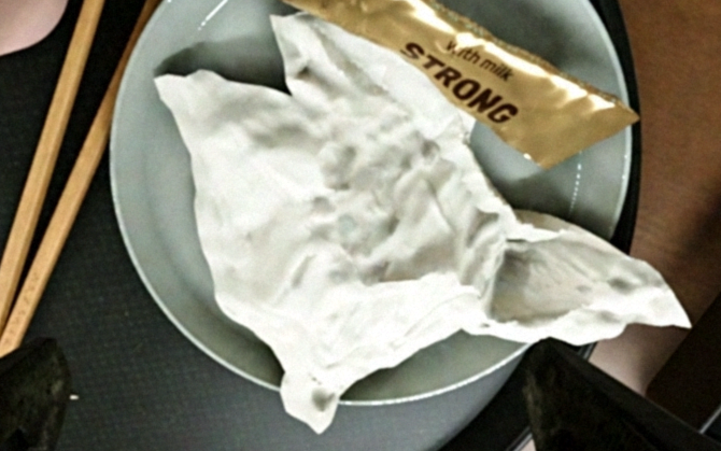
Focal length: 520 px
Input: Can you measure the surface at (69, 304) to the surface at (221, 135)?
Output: Just about 116 millimeters.
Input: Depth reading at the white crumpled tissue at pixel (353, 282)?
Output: That's 171 millimeters.
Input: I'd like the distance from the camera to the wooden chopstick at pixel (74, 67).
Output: Roughly 181 millimeters from the viewpoint.
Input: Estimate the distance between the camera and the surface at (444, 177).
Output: Around 194 millimeters.
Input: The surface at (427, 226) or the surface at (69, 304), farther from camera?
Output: My answer is the surface at (69, 304).
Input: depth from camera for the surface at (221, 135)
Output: The surface at (221, 135) sits about 169 millimeters away.
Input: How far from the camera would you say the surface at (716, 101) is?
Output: 218 millimeters or so.
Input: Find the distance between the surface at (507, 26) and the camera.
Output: Its depth is about 192 millimeters.
